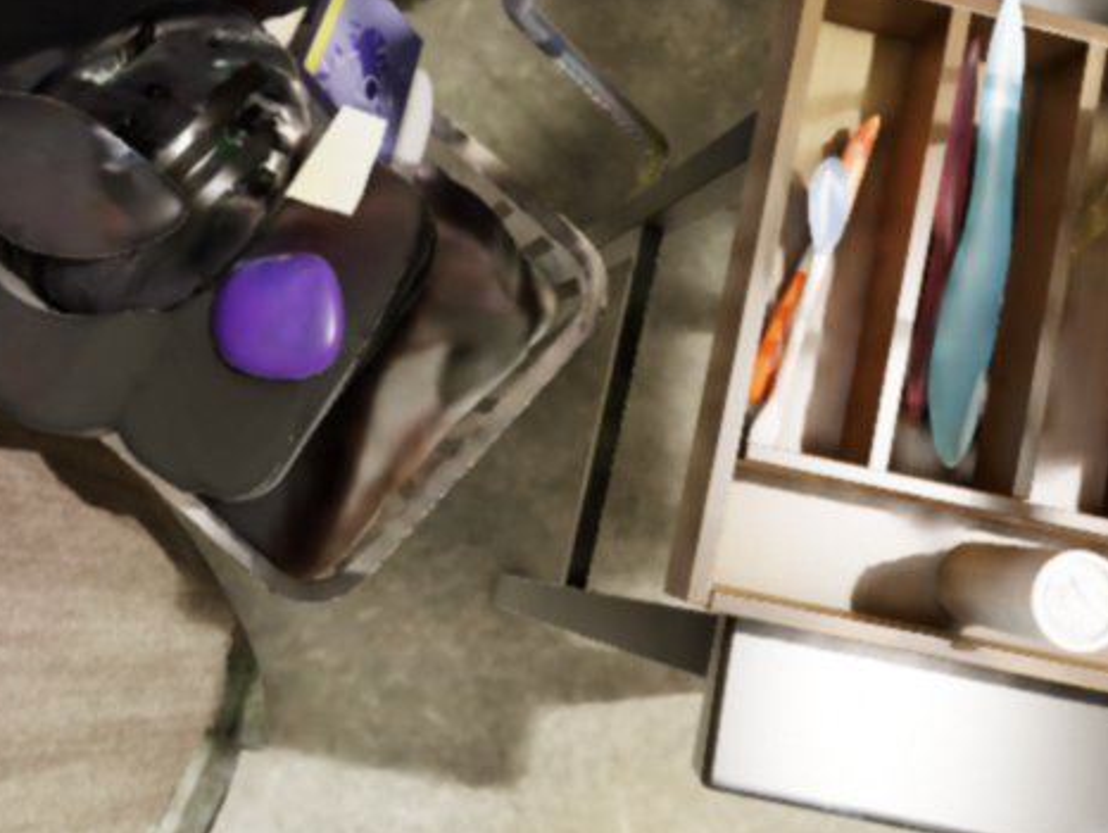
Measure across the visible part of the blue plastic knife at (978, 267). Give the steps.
True span ≈ 20.6 cm
Edges: (942, 461), (1022, 31)
Apparent span = √((1022 − 942)² + (461 − 31)²) = 437 px
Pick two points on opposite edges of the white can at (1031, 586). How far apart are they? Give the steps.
True span ≈ 3.8 cm
Edges: (1027, 637), (1035, 547)
Apparent span = √((1035 − 1027)² + (637 − 547)²) = 90 px
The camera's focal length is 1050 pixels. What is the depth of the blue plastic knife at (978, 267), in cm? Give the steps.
Distance from the camera = focal length × true span / apparent span = 1050 × 20.6 / 437 = 49.5 cm
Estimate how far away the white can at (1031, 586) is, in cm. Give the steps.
Distance from the camera = focal length × true span / apparent span = 1050 × 3.8 / 90 = 44.3 cm
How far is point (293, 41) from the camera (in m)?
0.906
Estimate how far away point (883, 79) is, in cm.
53.4
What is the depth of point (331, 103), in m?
0.873
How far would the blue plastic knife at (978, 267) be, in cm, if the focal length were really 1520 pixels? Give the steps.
Distance from the camera = focal length × true span / apparent span = 1520 × 20.6 / 437 = 71.7 cm
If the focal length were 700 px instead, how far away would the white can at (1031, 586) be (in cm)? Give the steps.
Distance from the camera = focal length × true span / apparent span = 700 × 3.8 / 90 = 29.6 cm
